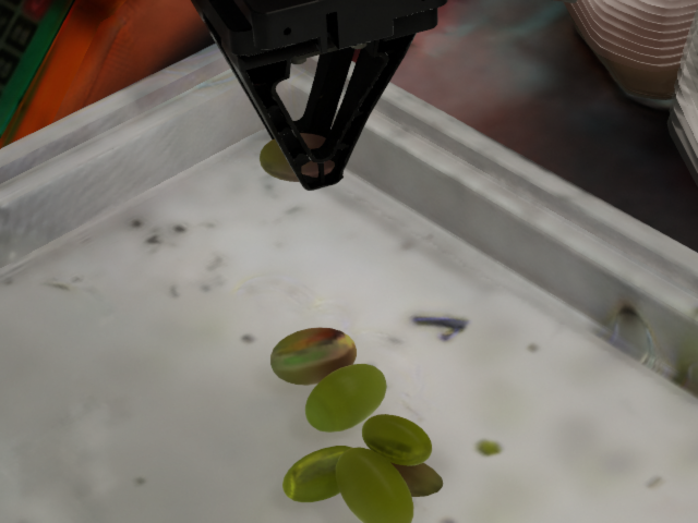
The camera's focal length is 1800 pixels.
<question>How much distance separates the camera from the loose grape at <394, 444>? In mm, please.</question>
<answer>Roughly 589 millimetres.</answer>
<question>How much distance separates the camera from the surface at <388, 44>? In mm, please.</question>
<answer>Roughly 599 millimetres.</answer>
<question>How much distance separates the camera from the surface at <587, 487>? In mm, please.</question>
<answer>Roughly 603 millimetres.</answer>
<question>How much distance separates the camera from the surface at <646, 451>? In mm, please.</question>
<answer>Roughly 615 millimetres.</answer>
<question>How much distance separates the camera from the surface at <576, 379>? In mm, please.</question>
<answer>Roughly 644 millimetres.</answer>
